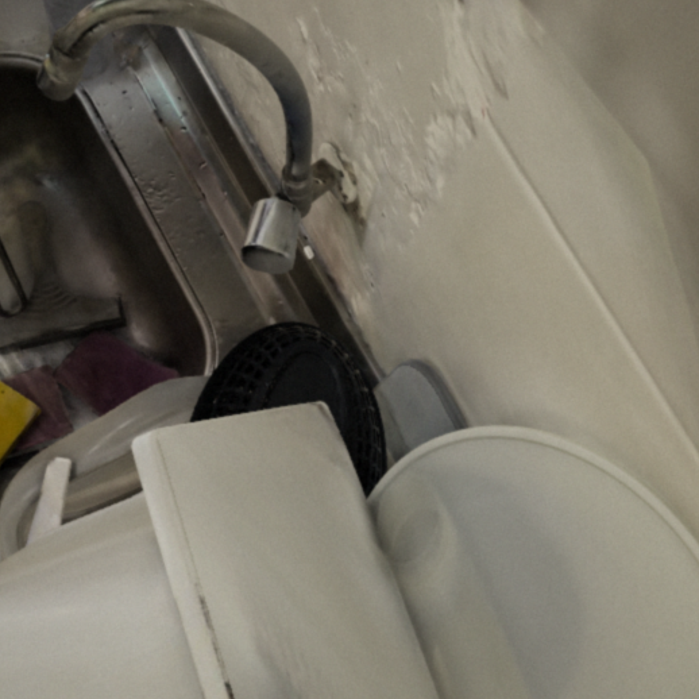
Question: depth of the metal tap @ (62, 60)
[millimetres] Use a full sentence.
Answer: From the viewpoint of this photo, the metal tap @ (62, 60) is 544 mm away.

Question: Does the surface at (269, 572) lie farther from the camera than the surface at (46, 522)?
Answer: no

Question: Which one is closer up, the surface at (150, 657) or the surface at (355, 482)? Use a full sentence.
Answer: Between the surface at (150, 657) and the surface at (355, 482), the one that comes first in depth is the surface at (150, 657).

Question: What's the z-distance of the surface at (38, 141) from the camera? [millimetres] Tell me briefly.
Answer: The depth of the surface at (38, 141) is 1041 mm.

Question: what depth is the surface at (43, 231) at
[millimetres] Use a full sentence.
Answer: Measured from the camera, the surface at (43, 231) is 1025 mm away.

Question: From the camera, how far is the surface at (259, 599)? [millimetres] Use a full sentence.
Answer: The estimated depth of the surface at (259, 599) from the camera is 515 mm.

Question: How long would a straight line from the surface at (269, 572) to the surface at (46, 522) be? [millimetres] Use a full sentence.
Answer: Measured in 3D, the distance from the surface at (269, 572) to the surface at (46, 522) is 260 mm.

Question: Estimate the true distance between the metal tap @ (62, 60) and the surface at (150, 657). [millimetres] Use a full sentence.
Answer: In the real scene, the metal tap @ (62, 60) and the surface at (150, 657) are separated by 325 mm, point to point.

